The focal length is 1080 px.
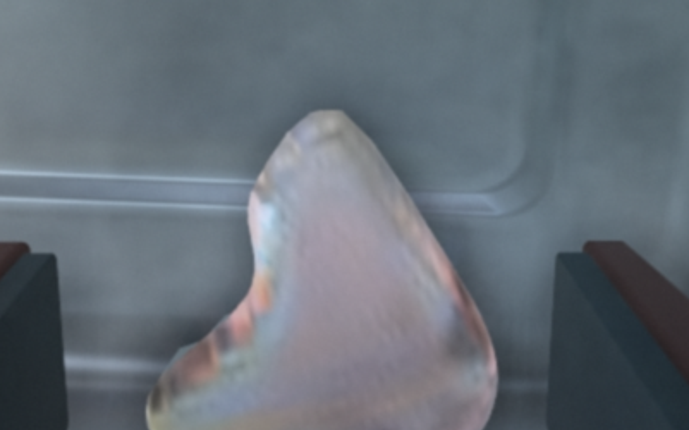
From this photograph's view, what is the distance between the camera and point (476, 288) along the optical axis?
13.1cm

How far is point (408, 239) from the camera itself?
11.9 cm

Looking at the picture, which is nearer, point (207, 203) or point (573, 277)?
point (573, 277)

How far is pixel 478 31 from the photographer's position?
122 millimetres

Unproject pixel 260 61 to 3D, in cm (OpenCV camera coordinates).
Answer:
(-1.0, -1.7, 12.2)

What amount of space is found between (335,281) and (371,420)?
16 millimetres

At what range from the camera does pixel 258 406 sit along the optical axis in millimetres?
118

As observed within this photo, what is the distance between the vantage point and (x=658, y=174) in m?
0.128

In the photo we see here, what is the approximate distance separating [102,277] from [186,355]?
0.016m

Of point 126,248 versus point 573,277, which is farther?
point 126,248

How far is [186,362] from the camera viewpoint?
123 millimetres

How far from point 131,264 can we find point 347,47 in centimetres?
3.7

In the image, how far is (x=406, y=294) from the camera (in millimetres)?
118

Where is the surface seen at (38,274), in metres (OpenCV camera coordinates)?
(-0.029, 0.006, 0.102)

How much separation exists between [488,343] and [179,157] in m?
0.041

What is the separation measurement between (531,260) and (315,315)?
2.9cm

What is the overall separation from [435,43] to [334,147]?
1.7 centimetres

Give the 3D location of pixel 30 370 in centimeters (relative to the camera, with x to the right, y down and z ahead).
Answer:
(-2.9, 1.4, 9.8)

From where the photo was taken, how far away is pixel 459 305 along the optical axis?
0.120 m

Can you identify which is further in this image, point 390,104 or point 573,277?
point 390,104

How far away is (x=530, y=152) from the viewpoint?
0.126 meters
